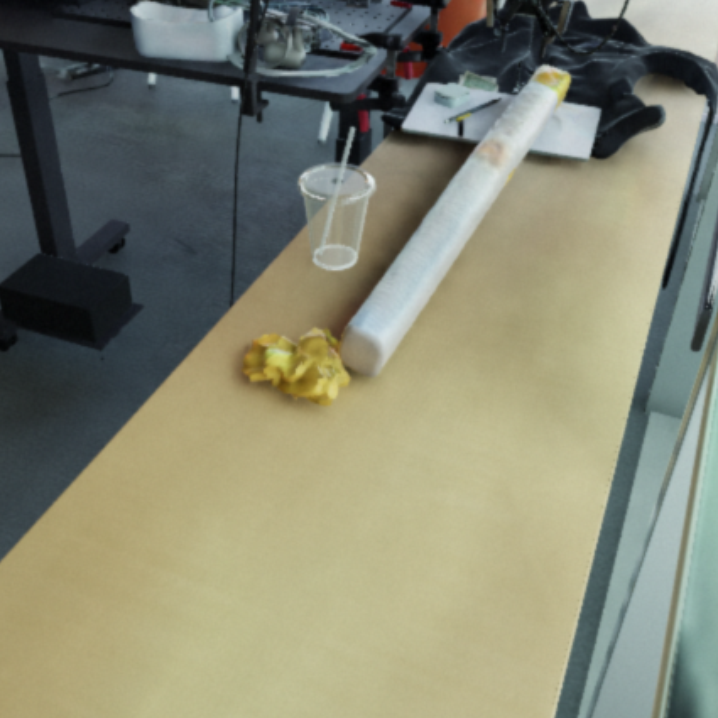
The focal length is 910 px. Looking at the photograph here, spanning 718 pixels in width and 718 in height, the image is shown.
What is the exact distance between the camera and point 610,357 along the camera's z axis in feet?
3.365

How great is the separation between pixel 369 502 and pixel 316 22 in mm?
908

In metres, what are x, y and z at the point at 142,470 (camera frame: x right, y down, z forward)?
(-0.206, 0.106, 0.858)

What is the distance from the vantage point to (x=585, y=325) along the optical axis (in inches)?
42.25

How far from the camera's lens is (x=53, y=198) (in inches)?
83.15

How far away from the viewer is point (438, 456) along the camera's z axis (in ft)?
2.916

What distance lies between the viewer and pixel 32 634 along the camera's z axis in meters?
0.711

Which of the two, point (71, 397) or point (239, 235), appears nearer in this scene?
point (71, 397)

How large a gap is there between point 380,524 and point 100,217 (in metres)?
2.060

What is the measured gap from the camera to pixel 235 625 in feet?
2.385

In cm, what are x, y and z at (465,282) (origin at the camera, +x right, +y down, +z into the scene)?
(13.2, -9.5, 113.6)

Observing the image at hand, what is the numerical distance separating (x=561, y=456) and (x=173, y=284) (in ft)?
5.405

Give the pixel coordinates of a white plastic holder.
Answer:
(198, 27)

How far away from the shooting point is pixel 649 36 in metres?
1.912

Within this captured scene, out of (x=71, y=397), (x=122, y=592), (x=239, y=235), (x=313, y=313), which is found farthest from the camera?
(x=239, y=235)

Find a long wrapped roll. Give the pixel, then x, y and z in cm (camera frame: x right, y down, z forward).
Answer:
(448, 228), at (10.9, -15.9, 110.7)

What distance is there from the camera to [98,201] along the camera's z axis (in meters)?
2.710

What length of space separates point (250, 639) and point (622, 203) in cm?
87.6

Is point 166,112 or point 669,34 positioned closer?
point 669,34
